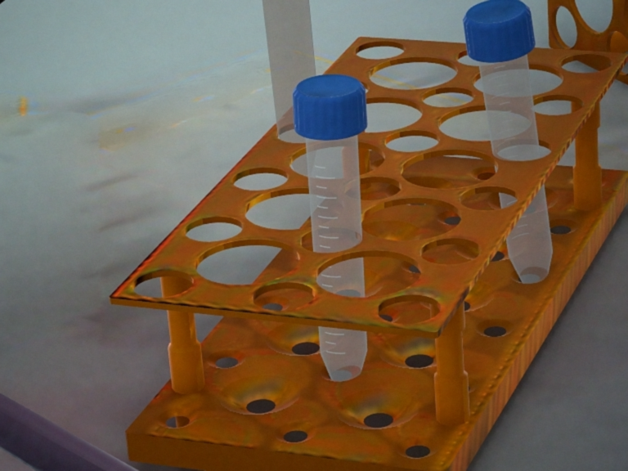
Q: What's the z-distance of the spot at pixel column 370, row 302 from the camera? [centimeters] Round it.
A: 70 centimetres
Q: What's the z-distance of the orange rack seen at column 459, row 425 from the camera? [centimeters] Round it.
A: 72 centimetres
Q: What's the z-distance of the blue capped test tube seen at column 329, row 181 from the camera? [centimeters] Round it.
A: 72 centimetres
